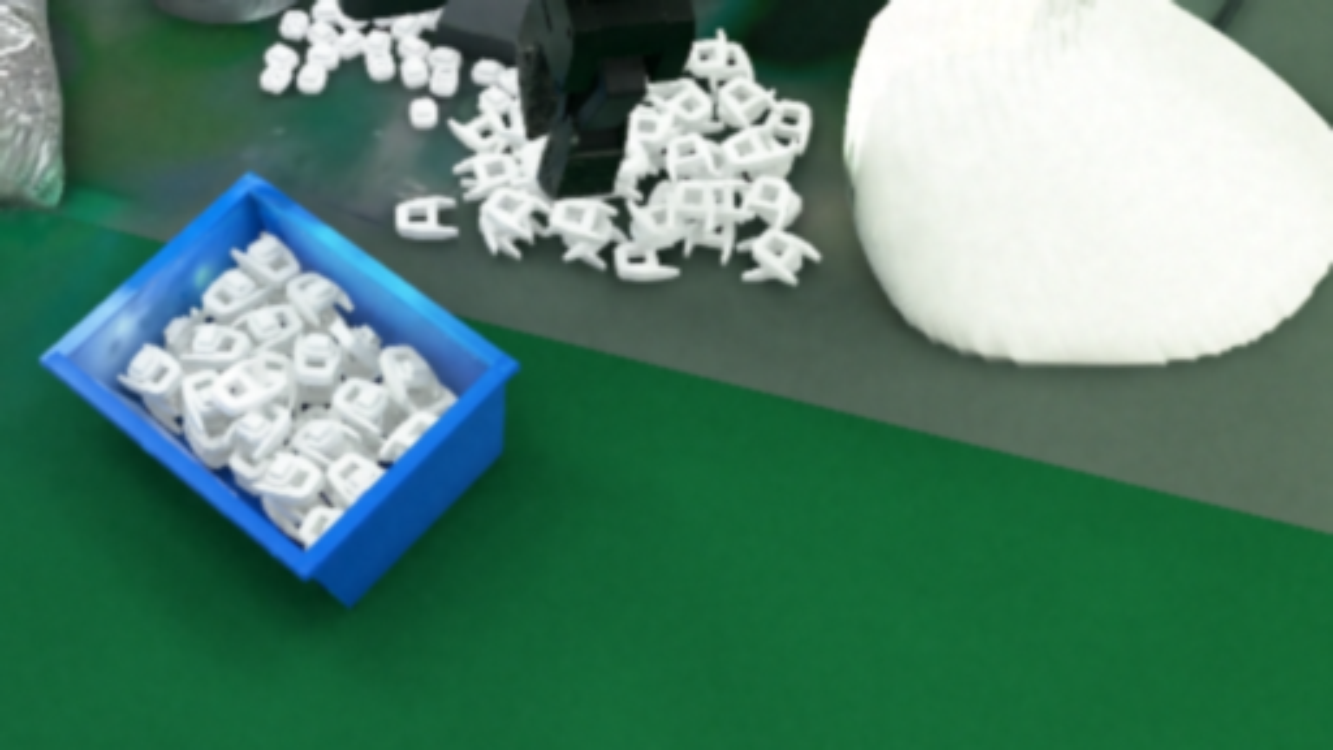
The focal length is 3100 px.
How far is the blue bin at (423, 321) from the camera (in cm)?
147.0
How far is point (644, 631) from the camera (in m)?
1.39
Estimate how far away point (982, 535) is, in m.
1.43
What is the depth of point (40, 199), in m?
1.55
